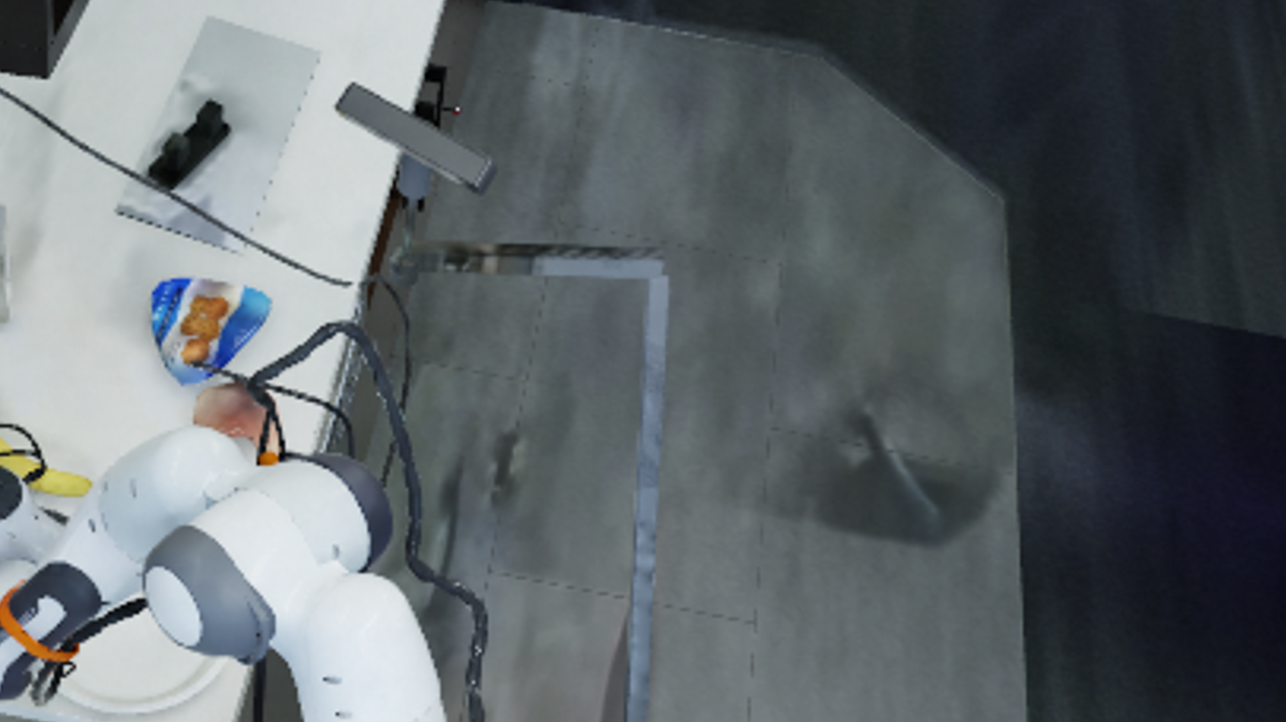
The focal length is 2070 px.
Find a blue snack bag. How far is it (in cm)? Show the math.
Position in the image: (223, 321)
Edges: (152, 332), (259, 332)
Span in pixels = 259 - 152 = 107 px
Real span ≈ 13.5 cm
Depth = focal length · real span / span in pixels = 2070 · 13.5 / 107 = 261.2 cm
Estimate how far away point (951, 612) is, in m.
3.593
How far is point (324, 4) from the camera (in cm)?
322.8
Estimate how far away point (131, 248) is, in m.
2.771
